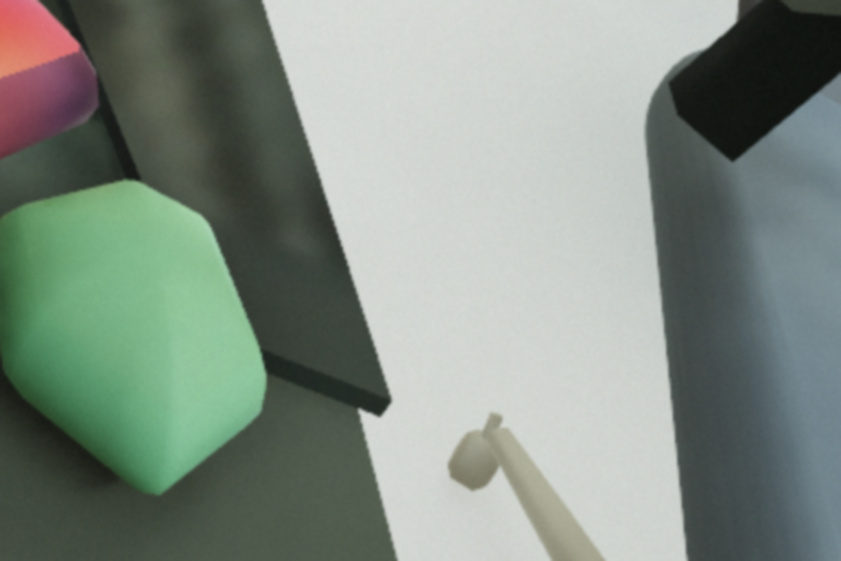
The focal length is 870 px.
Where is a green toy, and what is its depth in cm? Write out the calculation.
Location: (114, 356)
Opposite edges: (64, 194), (180, 477)
Size in the image = √((180 − 64)² + (477 − 194)²) = 306 px
Real size ≈ 3.8 cm
Distance = focal length × real size ÷ size in the image = 870 × 3.8 ÷ 306 = 10.8 cm
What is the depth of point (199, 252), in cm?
11.0
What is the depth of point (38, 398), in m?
0.103
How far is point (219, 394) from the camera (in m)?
0.104
